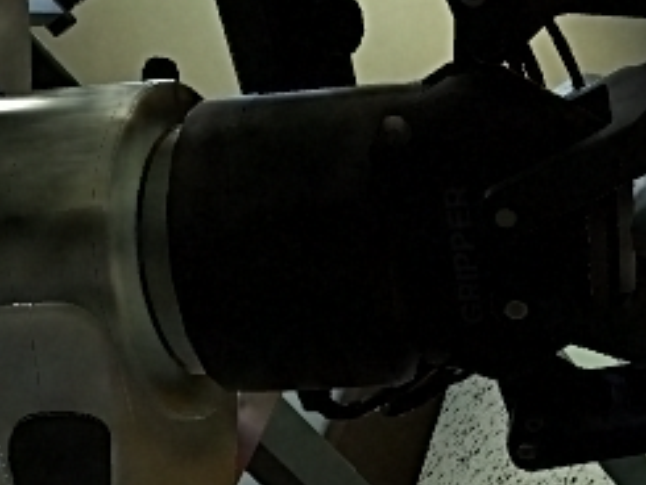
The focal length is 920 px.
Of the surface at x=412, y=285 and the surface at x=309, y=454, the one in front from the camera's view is the surface at x=412, y=285.
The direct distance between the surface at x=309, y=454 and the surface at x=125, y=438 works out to 1277 mm.
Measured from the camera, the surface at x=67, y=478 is 207 mm away.
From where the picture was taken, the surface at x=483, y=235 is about 214 mm away.
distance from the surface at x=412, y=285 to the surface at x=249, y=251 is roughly 42 mm
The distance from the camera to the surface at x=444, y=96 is 200 mm.
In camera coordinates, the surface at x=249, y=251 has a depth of 203 mm.
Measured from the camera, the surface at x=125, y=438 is 206 mm away.
